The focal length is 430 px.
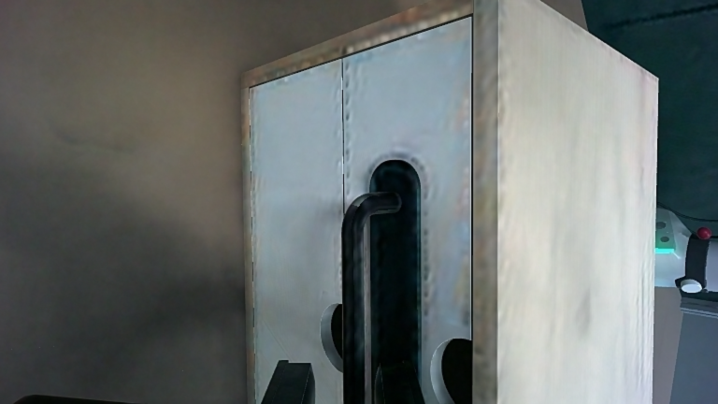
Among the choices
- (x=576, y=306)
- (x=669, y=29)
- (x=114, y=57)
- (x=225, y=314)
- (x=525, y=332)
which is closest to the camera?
(x=525, y=332)

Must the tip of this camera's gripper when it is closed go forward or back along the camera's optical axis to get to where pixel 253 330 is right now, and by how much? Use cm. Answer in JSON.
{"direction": "forward", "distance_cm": 11.9}

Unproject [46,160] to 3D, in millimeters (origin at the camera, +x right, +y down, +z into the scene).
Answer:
(-174, -23, 240)

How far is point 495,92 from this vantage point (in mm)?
173

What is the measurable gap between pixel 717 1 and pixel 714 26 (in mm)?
51

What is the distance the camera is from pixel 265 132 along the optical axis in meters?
0.299

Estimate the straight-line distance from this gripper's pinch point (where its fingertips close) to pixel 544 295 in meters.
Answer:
0.102

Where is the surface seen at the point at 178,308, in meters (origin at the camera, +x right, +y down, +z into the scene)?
(-0.123, 0.072, 0.293)

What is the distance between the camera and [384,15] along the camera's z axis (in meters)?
0.426

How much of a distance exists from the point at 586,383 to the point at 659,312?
1262 millimetres

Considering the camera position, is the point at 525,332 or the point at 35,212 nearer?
the point at 525,332

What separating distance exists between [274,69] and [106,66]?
0.328ft

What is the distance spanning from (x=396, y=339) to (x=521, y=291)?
0.065 meters

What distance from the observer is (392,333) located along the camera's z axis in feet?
0.709

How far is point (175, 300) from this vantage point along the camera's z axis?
0.291 metres

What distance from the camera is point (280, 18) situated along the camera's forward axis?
34.3cm

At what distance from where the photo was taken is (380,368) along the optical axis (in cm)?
19.4

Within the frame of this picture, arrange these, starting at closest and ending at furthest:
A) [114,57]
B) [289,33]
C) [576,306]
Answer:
[576,306] → [114,57] → [289,33]

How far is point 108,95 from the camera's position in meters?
0.261

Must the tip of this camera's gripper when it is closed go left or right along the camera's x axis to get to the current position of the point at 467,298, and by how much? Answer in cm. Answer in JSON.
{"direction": "right", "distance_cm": 5.3}

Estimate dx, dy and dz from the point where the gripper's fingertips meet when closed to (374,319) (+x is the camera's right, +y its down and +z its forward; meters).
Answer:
(0.014, -0.022, 0.023)

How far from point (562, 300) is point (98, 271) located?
0.864ft

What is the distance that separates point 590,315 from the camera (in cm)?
25.0

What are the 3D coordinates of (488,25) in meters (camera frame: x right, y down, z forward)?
(0.052, -0.071, 0.174)

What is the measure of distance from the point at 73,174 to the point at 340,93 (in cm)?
16.1

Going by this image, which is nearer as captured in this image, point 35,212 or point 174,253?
point 35,212
